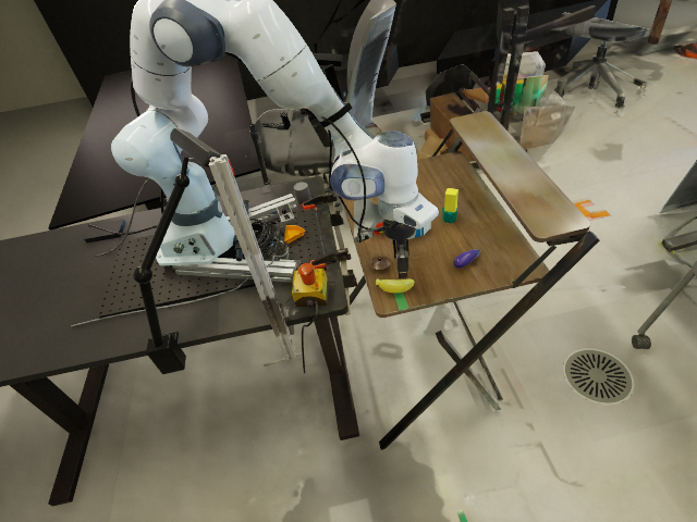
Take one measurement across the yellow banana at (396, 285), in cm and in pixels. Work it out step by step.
Physical size ≈ 8.4 cm
Edge pixels: (379, 285), (412, 286)
Apparent size = √((412 − 379)² + (286 − 285)²) = 33 px
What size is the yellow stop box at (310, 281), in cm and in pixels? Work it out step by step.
Physical size ≈ 11.0 cm
Edge pixels: (310, 263), (310, 307)
Apparent size = 307 − 263 = 44 px
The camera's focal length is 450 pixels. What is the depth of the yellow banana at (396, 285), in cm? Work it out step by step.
Distance = focal length × physical size ÷ apparent size = 450 × 8.4 ÷ 33 = 114.5 cm
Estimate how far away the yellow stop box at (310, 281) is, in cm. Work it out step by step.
Distance = focal length × physical size ÷ apparent size = 450 × 11.0 ÷ 44 = 112.5 cm
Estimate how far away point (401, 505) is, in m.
1.420
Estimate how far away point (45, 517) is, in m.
1.535
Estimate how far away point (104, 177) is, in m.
1.723
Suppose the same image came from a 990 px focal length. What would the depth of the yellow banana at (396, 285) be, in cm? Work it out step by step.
Distance = focal length × physical size ÷ apparent size = 990 × 8.4 ÷ 33 = 252.0 cm
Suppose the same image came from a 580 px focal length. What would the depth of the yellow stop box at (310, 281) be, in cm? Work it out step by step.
Distance = focal length × physical size ÷ apparent size = 580 × 11.0 ÷ 44 = 145.0 cm
